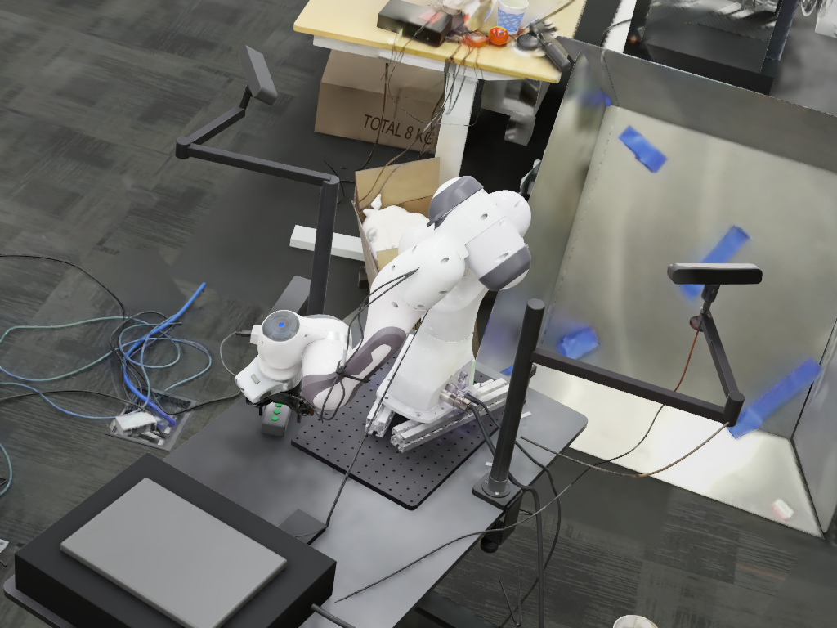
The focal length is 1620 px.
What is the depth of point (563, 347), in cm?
461.6
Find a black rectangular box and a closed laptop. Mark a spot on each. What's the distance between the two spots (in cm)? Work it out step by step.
Black rectangular box: pixel (391, 19), depth ≈ 467.4 cm
Closed laptop: pixel (178, 567), depth ≈ 283.7 cm
Gap in the image plane ≈ 133.5 cm
Depth gap = 467.4 - 283.7 = 183.7 cm
Straight-line distance = √(gap in the image plane² + depth gap²) = √(133.5² + 183.7²) = 227.1 cm
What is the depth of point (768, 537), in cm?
437.9
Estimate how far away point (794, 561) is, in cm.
432.1
